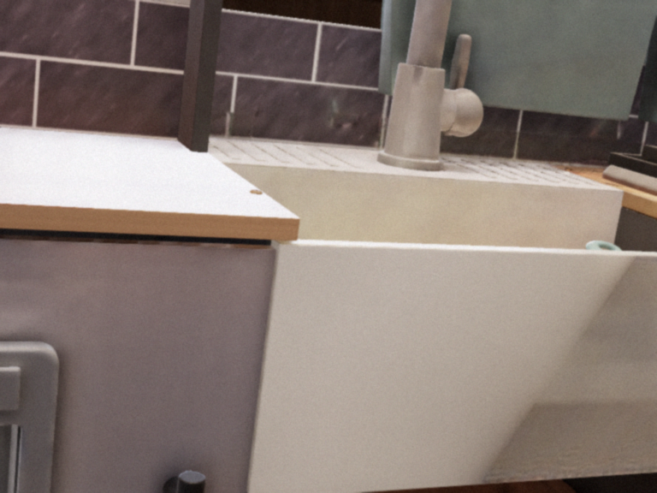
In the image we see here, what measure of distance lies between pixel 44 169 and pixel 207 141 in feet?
0.51

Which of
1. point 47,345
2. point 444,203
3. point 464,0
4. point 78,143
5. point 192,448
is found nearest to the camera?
point 47,345

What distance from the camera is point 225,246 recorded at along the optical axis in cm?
51.3

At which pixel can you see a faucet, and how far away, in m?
(432,20), 0.730 m

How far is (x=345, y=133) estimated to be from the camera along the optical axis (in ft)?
2.65

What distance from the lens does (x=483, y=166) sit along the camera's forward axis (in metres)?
0.81

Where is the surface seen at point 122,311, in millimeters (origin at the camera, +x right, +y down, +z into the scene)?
(-102, 32, 500)

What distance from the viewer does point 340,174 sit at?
69.2 cm

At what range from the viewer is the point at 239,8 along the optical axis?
0.90m

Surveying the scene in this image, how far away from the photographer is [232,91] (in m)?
0.77

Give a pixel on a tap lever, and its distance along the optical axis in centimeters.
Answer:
[465, 106], 75.4 centimeters

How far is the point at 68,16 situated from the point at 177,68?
0.08 metres

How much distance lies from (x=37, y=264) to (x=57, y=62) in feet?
0.82

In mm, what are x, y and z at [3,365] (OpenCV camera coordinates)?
(-152, 56, 474)

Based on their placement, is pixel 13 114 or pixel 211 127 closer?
pixel 13 114

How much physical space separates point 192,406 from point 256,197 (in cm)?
11.8

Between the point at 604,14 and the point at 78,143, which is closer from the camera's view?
the point at 78,143

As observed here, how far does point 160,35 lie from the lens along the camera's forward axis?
706 mm

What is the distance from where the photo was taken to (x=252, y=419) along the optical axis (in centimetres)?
54.1
